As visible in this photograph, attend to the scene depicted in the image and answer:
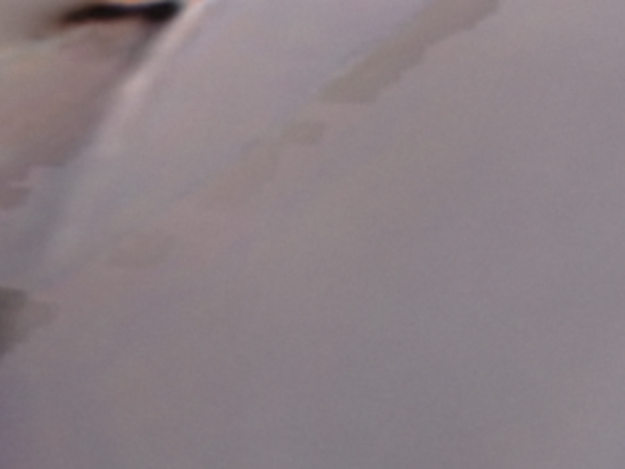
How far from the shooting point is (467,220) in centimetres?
45.1

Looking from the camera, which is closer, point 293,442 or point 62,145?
point 293,442

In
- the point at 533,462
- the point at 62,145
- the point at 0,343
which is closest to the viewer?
the point at 533,462

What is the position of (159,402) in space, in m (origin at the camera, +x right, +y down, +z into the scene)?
(-0.018, 0.020, 0.425)

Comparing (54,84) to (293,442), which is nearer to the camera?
(293,442)

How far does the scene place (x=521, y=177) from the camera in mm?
458

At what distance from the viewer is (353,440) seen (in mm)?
411

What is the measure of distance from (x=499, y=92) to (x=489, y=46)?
1.4cm

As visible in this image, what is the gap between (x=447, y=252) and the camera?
44.5 centimetres

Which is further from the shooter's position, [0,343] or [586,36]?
[586,36]

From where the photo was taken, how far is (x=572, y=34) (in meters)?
0.49

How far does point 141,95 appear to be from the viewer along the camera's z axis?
496mm

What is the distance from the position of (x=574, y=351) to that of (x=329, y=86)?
8.3 centimetres

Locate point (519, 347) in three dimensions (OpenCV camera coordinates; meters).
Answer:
(0.025, 0.013, 0.422)

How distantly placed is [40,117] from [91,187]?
0.02 m

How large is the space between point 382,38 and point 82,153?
4.7cm

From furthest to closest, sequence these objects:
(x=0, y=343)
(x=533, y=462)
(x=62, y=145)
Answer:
1. (x=62, y=145)
2. (x=0, y=343)
3. (x=533, y=462)

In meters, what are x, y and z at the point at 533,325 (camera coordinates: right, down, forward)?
(0.027, 0.011, 0.426)

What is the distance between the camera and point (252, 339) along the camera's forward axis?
0.43m

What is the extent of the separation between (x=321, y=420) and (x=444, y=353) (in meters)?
0.02

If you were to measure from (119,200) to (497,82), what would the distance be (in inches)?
2.14

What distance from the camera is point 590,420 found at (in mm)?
406

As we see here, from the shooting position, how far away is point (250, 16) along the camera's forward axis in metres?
0.51
